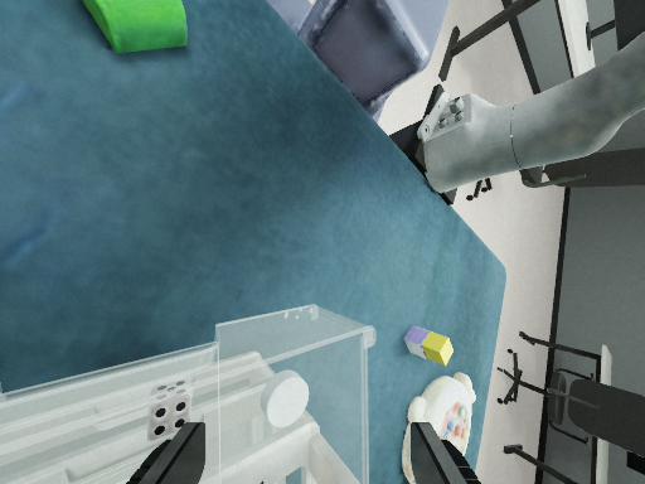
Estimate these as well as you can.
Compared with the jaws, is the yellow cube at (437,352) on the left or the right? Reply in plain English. Pretty sure it's right.
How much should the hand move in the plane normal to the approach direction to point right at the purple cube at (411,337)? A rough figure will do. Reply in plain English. Shift 18 centimetres right and 10 centimetres down.
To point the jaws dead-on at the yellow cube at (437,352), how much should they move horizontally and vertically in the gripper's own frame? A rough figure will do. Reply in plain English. You'd move 20 centimetres right and 10 centimetres down.
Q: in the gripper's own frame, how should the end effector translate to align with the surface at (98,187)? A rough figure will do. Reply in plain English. Translate 19 centimetres left and 13 centimetres up.
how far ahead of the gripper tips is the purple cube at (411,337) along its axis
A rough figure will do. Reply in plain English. Approximately 33 centimetres.
